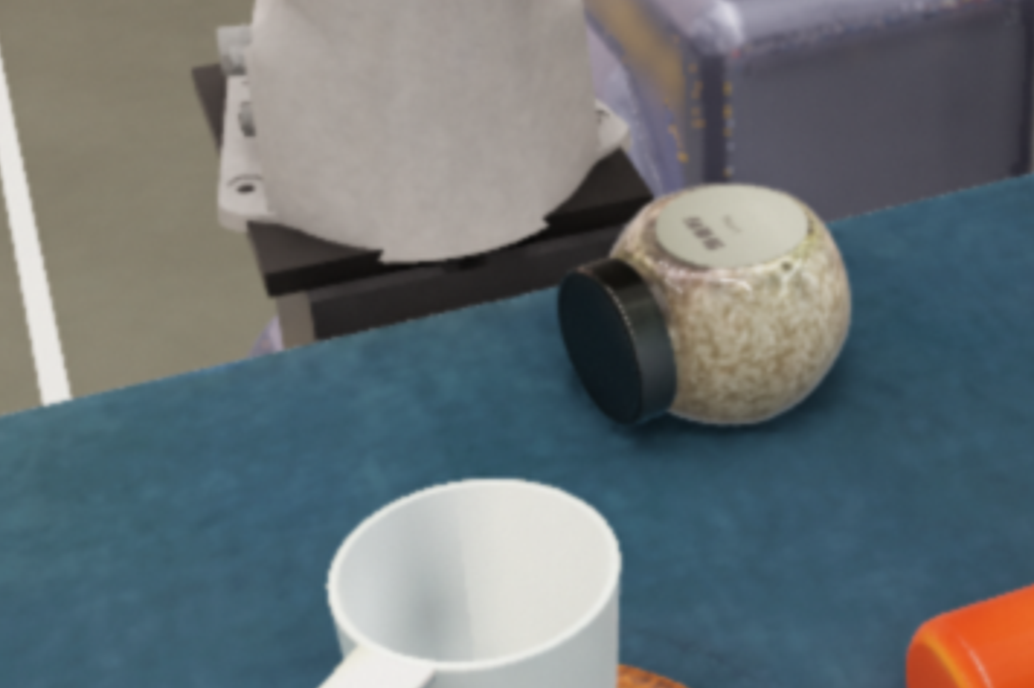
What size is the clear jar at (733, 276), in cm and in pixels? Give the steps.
True size ~ 9.5 cm
Edge pixels: (699, 186), (784, 410)
Apparent size = sqrt((784 - 699)**2 + (410 - 186)**2) = 240 px
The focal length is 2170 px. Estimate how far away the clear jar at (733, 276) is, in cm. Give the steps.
Depth = focal length * true size / apparent size = 2170 * 9.5 / 240 = 85.9 cm
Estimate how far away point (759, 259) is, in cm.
80.4
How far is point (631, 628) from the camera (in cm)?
73.2
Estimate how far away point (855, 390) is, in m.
0.849
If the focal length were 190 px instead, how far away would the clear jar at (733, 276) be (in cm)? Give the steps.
Depth = focal length * true size / apparent size = 190 * 9.5 / 240 = 7.5 cm
